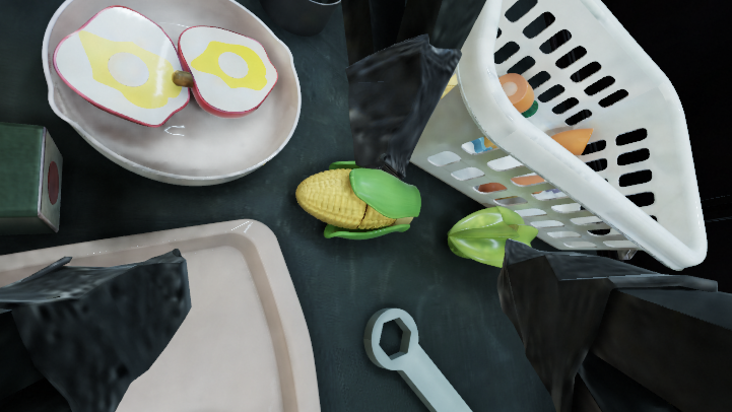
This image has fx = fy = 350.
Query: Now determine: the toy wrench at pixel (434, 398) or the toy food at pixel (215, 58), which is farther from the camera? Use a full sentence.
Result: Measured from the camera, the farther of the toy wrench at pixel (434, 398) and the toy food at pixel (215, 58) is the toy wrench.
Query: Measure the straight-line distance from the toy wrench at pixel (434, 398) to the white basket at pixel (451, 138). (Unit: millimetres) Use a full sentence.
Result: The toy wrench at pixel (434, 398) and the white basket at pixel (451, 138) are 174 millimetres apart.
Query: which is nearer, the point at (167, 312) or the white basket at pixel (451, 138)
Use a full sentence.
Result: Weighing the point at (167, 312) against the white basket at pixel (451, 138) for camera distance, the nearer is the point at (167, 312).
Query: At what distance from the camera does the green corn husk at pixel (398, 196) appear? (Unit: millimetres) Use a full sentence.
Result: The range from the camera to the green corn husk at pixel (398, 196) is 219 millimetres.
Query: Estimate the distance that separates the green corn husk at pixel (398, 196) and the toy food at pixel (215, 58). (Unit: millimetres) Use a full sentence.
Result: The real-world distance between the green corn husk at pixel (398, 196) and the toy food at pixel (215, 58) is approximately 131 millimetres.
